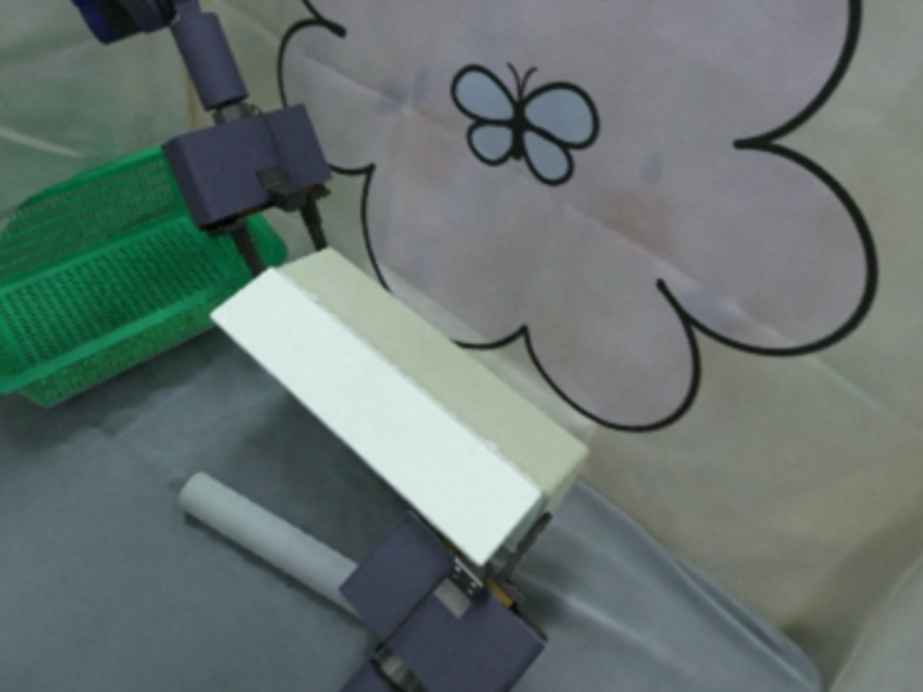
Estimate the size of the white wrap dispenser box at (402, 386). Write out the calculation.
Actual span ≈ 33.8 cm
Opposite edges: (272, 266), (541, 515)
Apparent span = √((541 − 272)² + (515 − 266)²) = 367 px
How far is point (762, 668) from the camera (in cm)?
72.1
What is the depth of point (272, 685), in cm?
65.3
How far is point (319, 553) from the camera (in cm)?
69.4
